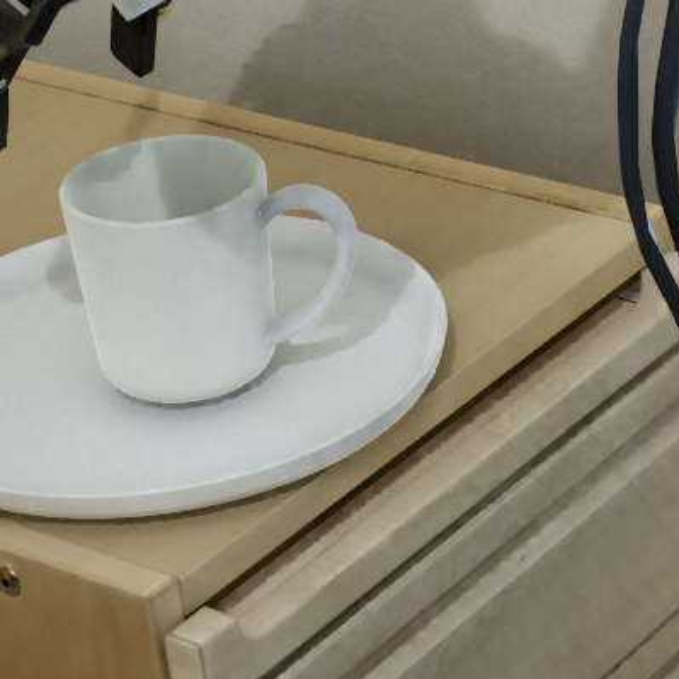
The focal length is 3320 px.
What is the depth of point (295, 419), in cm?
146.6
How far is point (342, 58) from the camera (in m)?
1.859
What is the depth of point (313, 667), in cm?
142.6
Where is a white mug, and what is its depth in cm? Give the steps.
Position in the image: (165, 252)
Opposite edges: (81, 292), (355, 223)
Size in pixels = √((355 − 81)² + (292 − 223)²) = 283 px
Real size ≈ 12.5 cm
Depth = focal length × real size / size in pixels = 3320 × 12.5 / 283 = 146.6 cm
